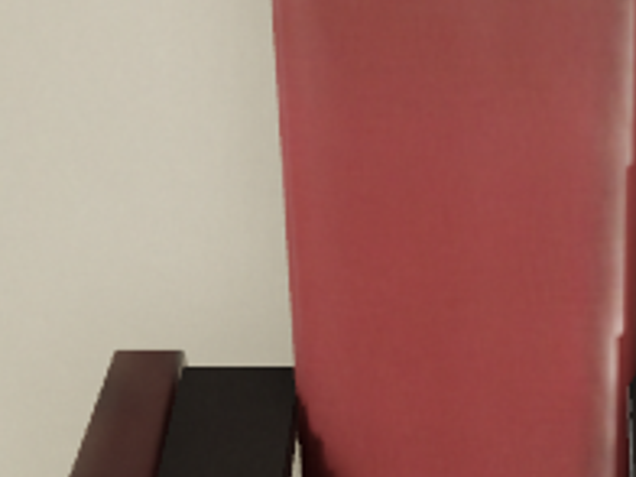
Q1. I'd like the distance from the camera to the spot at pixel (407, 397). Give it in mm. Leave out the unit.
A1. 103

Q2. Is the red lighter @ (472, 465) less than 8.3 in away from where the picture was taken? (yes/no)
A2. Yes.

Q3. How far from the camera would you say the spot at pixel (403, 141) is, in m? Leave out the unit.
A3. 0.096

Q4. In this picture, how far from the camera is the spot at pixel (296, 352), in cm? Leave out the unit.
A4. 10.4

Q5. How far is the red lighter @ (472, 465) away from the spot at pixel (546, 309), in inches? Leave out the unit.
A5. 0.5

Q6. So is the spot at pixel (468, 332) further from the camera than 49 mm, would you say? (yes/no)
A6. Yes.

